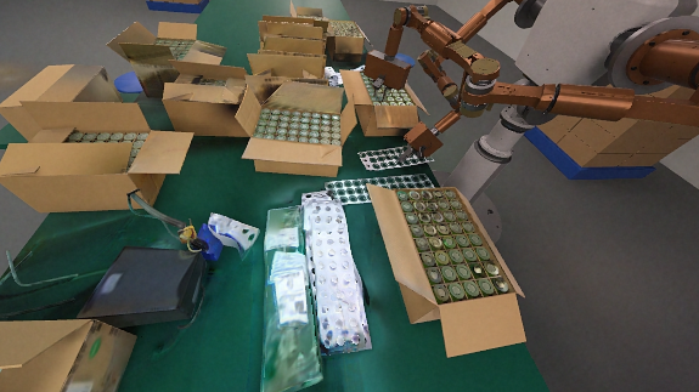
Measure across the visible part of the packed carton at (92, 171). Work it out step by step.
Physical size ≈ 31.2 cm
Edges: (92, 210), (94, 102)
Size in pixels = sqrt((94 - 92)^2 + (210 - 102)^2) = 108 px
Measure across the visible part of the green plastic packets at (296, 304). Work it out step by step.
Physical size ≈ 12.0 cm
Edges: (263, 304), (314, 304)
Size in pixels = 314 - 263 = 51 px
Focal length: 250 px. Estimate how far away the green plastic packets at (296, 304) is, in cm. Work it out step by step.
Distance = focal length * physical size / size in pixels = 250 * 12.0 / 51 = 58.8 cm
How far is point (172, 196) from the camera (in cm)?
79.0
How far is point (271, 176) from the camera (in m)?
0.887
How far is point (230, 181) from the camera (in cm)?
85.3
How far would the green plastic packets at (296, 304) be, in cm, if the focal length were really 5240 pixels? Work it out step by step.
Distance = focal length * physical size / size in pixels = 5240 * 12.0 / 51 = 1232.9 cm
